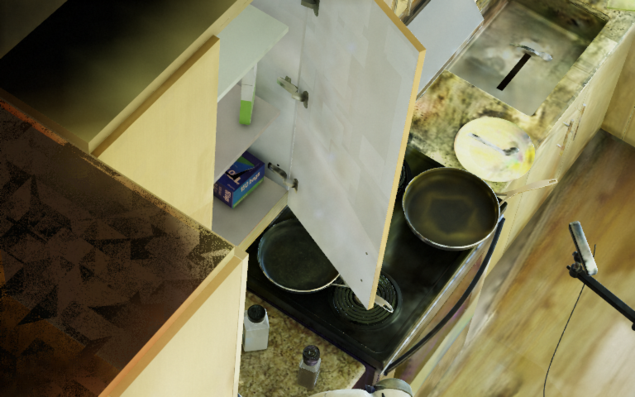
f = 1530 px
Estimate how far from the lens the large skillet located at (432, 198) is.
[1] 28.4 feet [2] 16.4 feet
[2] 16.4 feet
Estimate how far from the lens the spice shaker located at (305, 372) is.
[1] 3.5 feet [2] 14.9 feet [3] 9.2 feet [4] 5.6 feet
[2] 14.9 feet
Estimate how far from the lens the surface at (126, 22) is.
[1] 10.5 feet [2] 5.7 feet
[1] 10.5 feet
